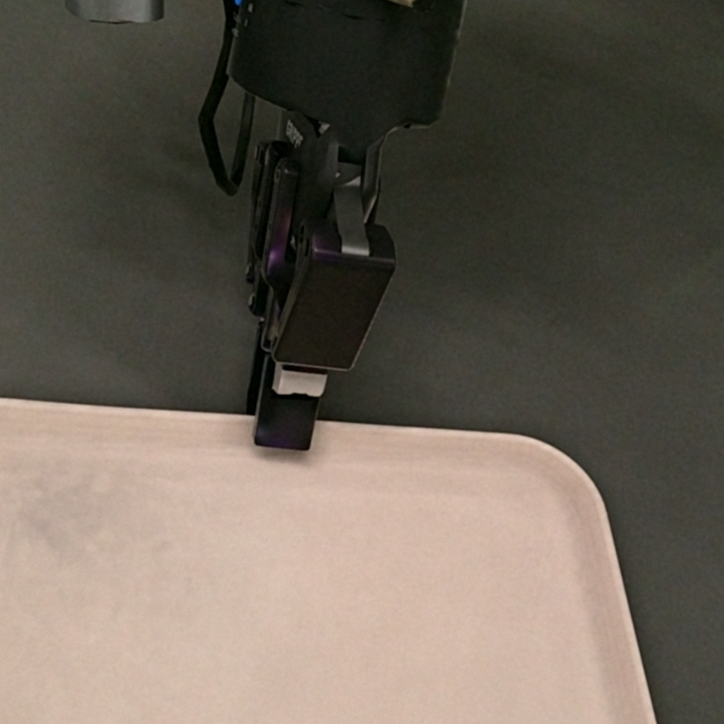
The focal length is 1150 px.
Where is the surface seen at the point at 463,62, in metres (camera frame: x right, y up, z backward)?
(0.056, 0.164, -0.626)

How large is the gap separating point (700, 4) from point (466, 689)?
1.657 feet

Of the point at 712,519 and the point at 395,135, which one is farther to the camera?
the point at 395,135

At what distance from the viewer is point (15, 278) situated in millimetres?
463

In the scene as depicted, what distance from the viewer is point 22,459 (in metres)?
0.414

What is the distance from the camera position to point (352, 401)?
0.472 m

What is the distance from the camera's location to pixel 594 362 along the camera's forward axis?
522 millimetres

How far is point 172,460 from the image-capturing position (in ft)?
1.411

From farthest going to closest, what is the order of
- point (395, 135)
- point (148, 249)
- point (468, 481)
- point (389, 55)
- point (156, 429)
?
point (395, 135) > point (148, 249) > point (468, 481) > point (156, 429) > point (389, 55)

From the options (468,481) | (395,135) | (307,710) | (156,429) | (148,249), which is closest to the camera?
(307,710)

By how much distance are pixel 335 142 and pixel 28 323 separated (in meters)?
0.162

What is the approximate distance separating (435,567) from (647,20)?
0.420 meters

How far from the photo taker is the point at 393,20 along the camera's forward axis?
350 mm

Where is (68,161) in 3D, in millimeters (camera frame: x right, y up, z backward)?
(-129, 89, -507)

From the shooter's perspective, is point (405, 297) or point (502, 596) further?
point (405, 297)

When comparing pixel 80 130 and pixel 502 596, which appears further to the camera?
pixel 80 130

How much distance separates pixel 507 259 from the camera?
54.6 centimetres

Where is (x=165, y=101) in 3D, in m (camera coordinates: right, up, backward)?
(-0.093, 0.124, -0.545)

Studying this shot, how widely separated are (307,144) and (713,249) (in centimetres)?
29.5

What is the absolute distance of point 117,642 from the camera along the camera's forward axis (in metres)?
0.385

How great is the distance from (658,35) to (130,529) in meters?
0.466

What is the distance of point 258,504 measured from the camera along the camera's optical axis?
42.9cm

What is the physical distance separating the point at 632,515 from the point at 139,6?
28.9 cm
